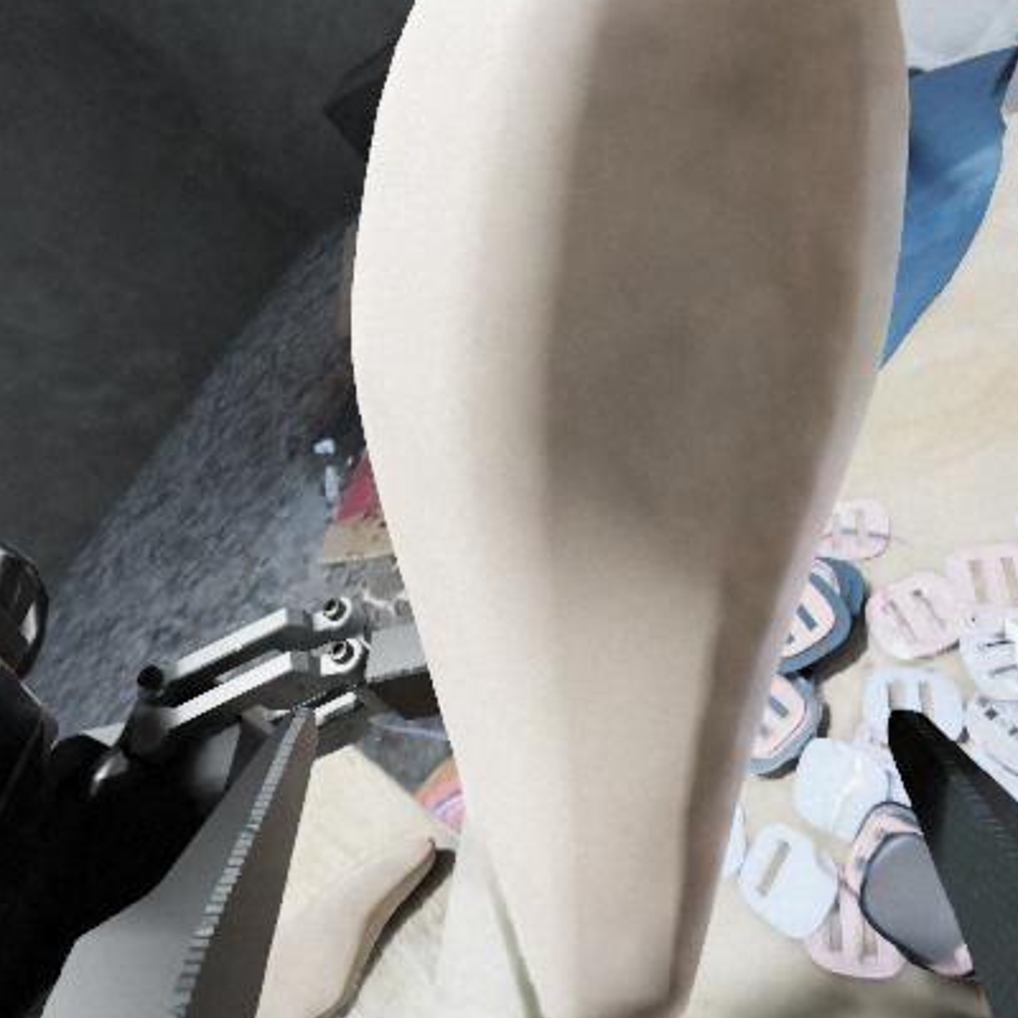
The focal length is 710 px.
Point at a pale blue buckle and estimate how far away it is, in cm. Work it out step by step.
Location: (800, 899)
Edge pixels: (764, 918), (815, 842)
Span in pixels = √((815 - 764)² + (918 - 842)²) = 92 px
Real span ≈ 4.2 cm
Depth = focal length × real span / span in pixels = 710 × 4.2 / 92 = 32.4 cm
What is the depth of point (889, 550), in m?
0.411
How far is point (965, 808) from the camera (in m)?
0.085
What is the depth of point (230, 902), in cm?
7.3
